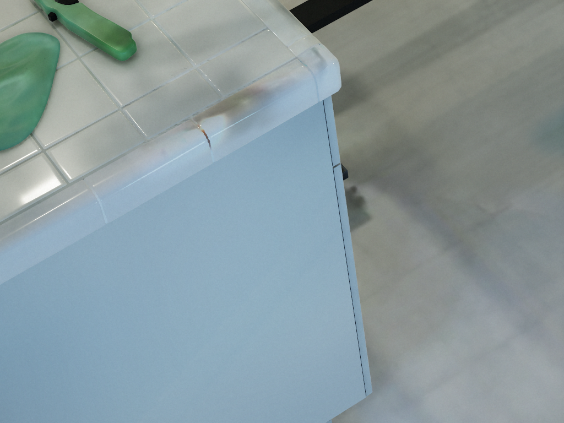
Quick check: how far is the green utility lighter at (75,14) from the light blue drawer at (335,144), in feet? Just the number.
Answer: 1.3
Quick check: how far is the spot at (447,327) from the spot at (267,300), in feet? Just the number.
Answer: 2.1
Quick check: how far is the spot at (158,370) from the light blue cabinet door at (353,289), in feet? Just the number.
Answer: 1.1
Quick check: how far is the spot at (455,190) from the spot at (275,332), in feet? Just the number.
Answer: 2.6
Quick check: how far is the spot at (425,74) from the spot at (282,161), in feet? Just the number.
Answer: 3.8
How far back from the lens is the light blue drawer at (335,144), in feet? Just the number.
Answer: 7.3
